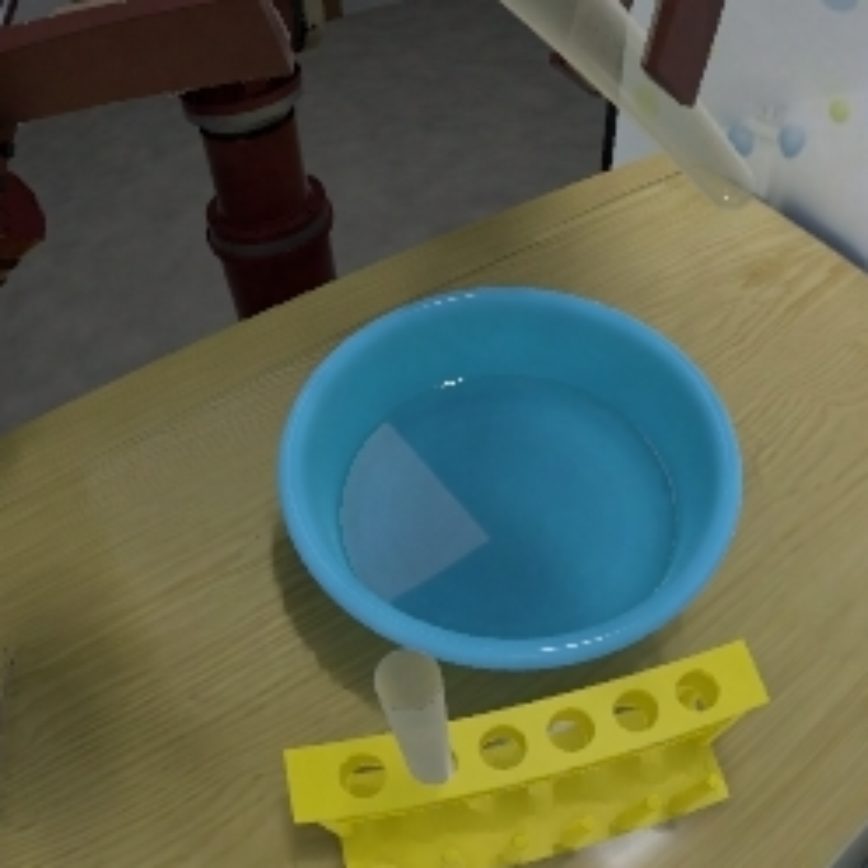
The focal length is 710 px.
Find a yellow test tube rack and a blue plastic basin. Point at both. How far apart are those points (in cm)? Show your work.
Yellow test tube rack: at (397, 831), depth ≈ 32.0 cm
Blue plastic basin: at (418, 428), depth ≈ 49.5 cm
Difference across the image ≈ 20.2 cm
Depth difference = 49.5 − 32.0 = 17.5 cm
Distance = √(difference across the image² + depth difference²) = √(20.2² + 17.5²) = 26.7 cm
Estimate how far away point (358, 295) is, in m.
0.62
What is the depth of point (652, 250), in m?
0.66
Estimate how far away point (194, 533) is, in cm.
45.9
